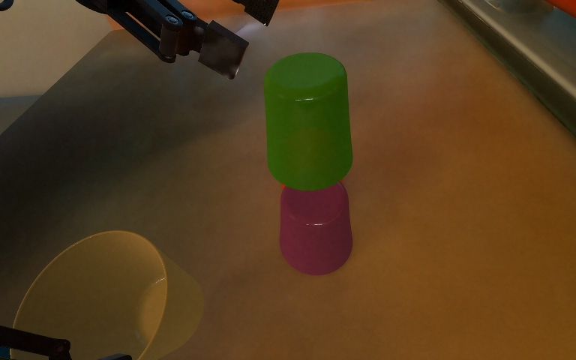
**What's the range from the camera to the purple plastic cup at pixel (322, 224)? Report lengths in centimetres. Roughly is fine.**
20cm

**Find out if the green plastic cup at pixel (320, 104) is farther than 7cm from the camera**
yes

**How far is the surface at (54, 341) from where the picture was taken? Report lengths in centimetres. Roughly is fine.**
11cm

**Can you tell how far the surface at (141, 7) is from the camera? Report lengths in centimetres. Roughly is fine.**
11cm

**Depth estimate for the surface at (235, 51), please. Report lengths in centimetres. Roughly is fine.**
12cm

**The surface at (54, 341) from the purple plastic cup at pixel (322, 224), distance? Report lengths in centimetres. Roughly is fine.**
16cm

